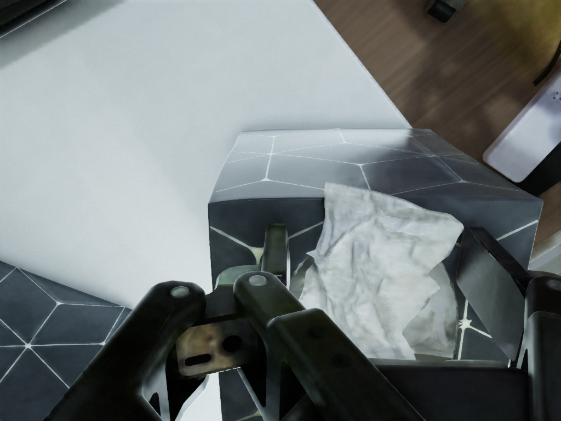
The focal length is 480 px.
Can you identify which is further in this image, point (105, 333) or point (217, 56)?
point (105, 333)

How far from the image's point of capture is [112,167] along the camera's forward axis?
293mm

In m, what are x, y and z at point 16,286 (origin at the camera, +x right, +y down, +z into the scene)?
(-0.166, 0.048, 0.301)

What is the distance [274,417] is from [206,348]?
0.023 m

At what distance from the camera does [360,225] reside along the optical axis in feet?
0.475

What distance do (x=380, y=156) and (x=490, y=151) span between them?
0.907 m

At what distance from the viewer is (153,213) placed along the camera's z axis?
0.304 metres

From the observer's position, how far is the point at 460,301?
171mm

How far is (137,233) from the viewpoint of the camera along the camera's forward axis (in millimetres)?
309

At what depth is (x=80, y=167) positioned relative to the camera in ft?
0.962

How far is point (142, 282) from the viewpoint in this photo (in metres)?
0.322

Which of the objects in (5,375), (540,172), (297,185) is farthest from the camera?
(540,172)

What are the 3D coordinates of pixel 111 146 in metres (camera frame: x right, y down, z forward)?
(-0.102, -0.039, 0.288)

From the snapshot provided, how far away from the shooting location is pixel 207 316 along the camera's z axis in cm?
11.3

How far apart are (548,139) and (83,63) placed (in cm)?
99.3

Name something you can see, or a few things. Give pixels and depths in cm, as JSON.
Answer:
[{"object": "tissue", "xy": [387, 250], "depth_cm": 14.3}]

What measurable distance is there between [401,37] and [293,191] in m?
0.895

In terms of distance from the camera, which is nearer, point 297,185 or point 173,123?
point 297,185
